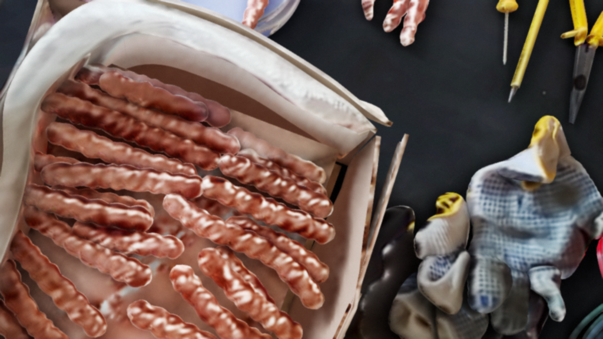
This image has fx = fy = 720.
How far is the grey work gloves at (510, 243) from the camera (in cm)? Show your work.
Real size ≈ 13.6 cm
Endpoints: (436, 208), (573, 272)
Size in the image = sqrt((573 - 436)^2 + (272 - 208)^2) = 151 px
Depth = focal length * real size / size in the image = 720 * 13.6 / 151 = 64.8 cm
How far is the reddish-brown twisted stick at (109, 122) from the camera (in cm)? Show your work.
Real size ≈ 13.3 cm
Endpoints: (43, 99), (218, 160)
Size in the image = sqrt((218 - 43)^2 + (160 - 99)^2) = 185 px
Depth = focal length * real size / size in the image = 720 * 13.3 / 185 = 51.8 cm
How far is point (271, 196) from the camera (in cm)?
54.8
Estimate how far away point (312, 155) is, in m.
0.55
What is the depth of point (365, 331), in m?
0.63
